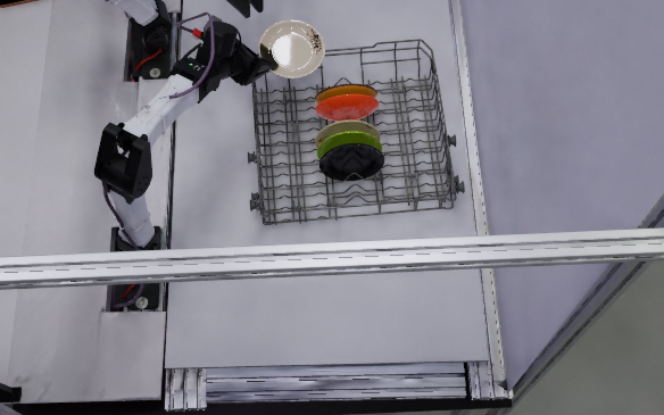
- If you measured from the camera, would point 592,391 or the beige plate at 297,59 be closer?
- the beige plate at 297,59
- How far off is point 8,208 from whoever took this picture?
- 2.02 metres
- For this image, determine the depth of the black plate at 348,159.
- 1.99 metres
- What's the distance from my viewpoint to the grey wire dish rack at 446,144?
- 1.96 metres
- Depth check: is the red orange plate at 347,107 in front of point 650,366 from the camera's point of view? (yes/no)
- yes
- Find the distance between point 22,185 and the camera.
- 2.04 metres
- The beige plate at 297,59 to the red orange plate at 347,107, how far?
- 0.16 metres
